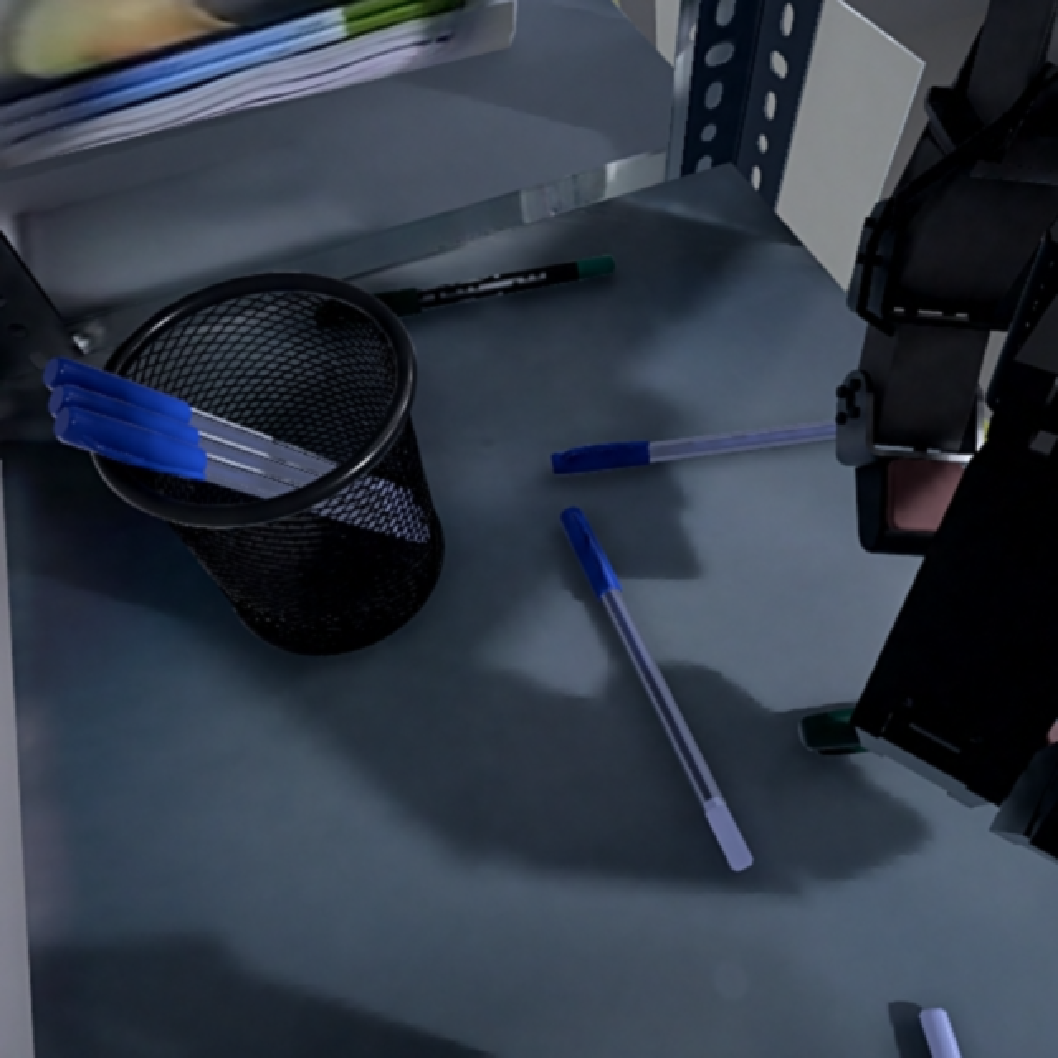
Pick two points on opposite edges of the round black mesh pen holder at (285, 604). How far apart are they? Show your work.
Physical size ≈ 12.8 cm
Edges: (162, 307), (433, 588)
Size in pixels = sqrt((433 - 162)^2 + (588 - 307)^2) = 390 px
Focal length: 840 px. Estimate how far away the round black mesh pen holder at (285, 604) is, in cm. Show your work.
Distance from the camera = focal length * physical size / size in pixels = 840 * 12.8 / 390 = 27.6 cm
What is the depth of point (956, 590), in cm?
13.8
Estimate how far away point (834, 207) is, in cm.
39.9
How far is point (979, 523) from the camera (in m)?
0.132
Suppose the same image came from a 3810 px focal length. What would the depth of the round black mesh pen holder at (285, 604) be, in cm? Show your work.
Distance from the camera = focal length * physical size / size in pixels = 3810 * 12.8 / 390 = 125.0 cm
